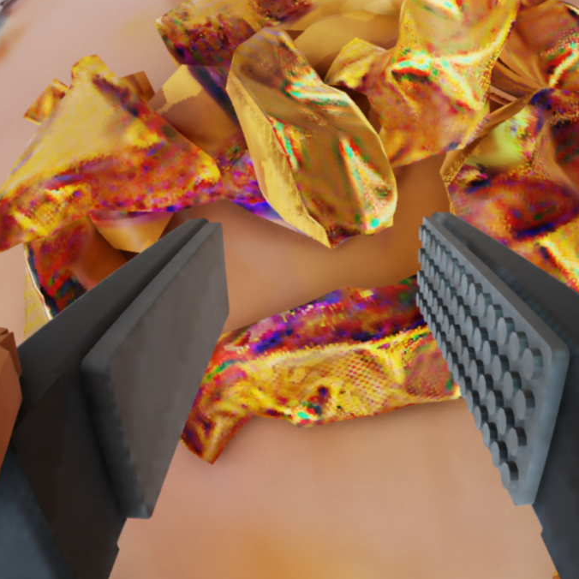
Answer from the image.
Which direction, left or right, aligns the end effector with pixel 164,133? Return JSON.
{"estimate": "left"}
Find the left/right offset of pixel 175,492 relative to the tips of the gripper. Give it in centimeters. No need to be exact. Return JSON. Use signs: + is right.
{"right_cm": -5}
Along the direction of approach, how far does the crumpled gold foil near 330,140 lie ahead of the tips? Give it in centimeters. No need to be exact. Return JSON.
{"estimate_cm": 4}
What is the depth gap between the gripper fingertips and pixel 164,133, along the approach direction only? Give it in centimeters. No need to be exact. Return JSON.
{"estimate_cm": 6}
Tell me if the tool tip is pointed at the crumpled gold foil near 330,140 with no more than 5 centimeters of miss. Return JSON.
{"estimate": true}
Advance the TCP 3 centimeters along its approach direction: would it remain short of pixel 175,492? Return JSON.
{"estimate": false}
